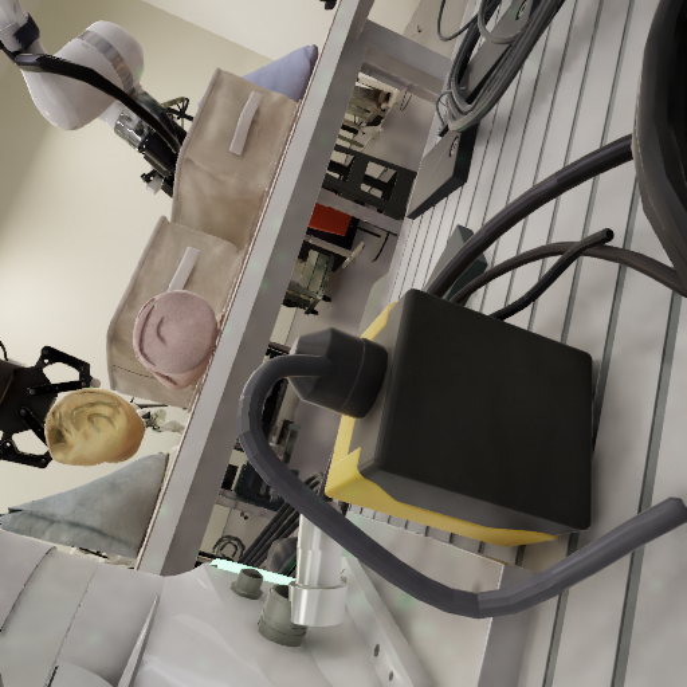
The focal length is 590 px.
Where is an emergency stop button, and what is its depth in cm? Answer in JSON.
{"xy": [404, 389], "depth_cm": 19.0}
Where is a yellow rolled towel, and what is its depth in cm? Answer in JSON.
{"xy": [79, 416], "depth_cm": 64.1}
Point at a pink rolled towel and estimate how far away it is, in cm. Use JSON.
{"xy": [185, 349], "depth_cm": 54.6}
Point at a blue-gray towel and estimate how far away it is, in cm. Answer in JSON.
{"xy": [74, 511], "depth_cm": 87.8}
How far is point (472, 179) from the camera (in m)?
0.45
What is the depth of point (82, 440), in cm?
63.4
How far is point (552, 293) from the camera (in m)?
0.28
